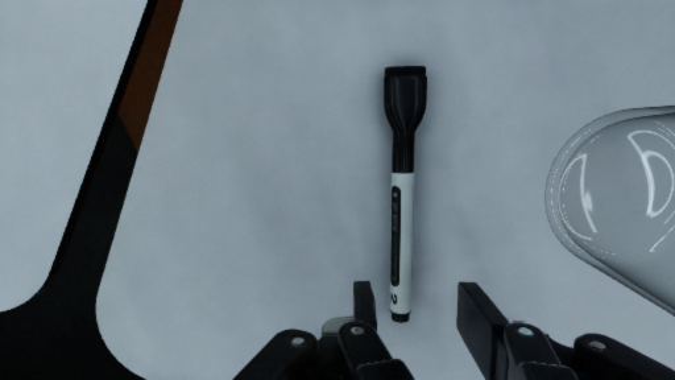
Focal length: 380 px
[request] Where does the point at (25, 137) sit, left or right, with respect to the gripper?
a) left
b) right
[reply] a
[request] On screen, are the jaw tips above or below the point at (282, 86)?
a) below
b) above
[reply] a
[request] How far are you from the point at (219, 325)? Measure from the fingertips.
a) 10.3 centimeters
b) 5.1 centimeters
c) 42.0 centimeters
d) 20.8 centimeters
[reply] a
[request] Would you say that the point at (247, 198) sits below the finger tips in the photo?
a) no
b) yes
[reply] a
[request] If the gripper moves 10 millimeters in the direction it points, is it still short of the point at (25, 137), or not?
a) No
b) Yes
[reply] b
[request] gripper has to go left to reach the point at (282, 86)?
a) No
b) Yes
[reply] b
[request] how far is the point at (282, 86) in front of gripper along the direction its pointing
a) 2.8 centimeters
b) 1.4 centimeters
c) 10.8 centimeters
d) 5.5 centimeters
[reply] a
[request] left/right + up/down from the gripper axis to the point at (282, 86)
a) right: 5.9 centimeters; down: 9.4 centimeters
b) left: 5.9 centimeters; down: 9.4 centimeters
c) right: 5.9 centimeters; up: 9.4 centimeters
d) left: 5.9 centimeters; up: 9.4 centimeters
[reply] d
